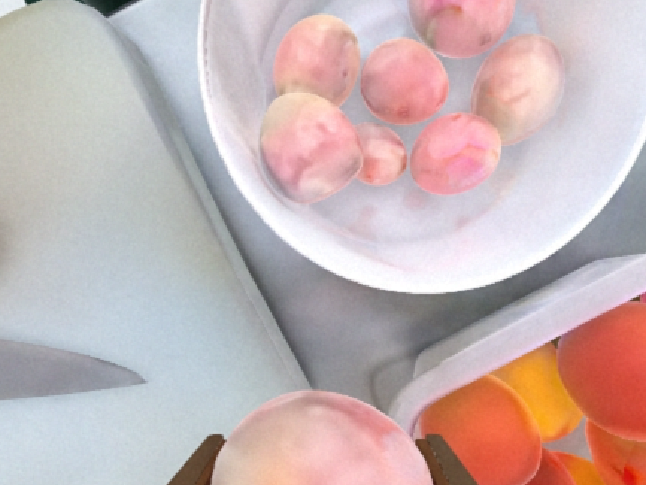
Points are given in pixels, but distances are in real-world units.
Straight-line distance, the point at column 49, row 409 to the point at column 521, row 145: 31.6 centimetres.
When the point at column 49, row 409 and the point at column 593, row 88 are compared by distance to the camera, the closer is the point at column 593, row 88.
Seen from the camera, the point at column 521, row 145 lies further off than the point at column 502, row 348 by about 6.8 centimetres.
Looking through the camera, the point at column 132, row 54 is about 20.0 centimetres away.
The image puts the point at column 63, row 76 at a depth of 19.7 centimetres.
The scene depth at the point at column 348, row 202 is 22.8 centimetres.
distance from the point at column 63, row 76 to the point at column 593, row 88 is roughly 26.4 centimetres
